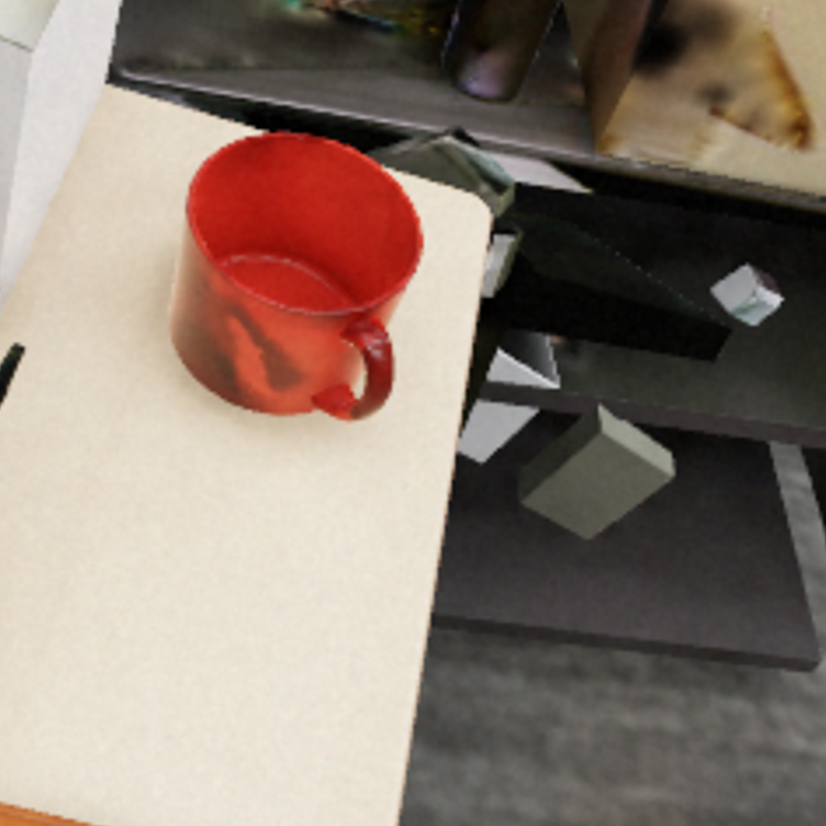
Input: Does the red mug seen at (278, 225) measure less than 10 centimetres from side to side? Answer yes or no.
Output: yes
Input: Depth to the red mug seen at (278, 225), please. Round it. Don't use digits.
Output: sixty-eight centimetres
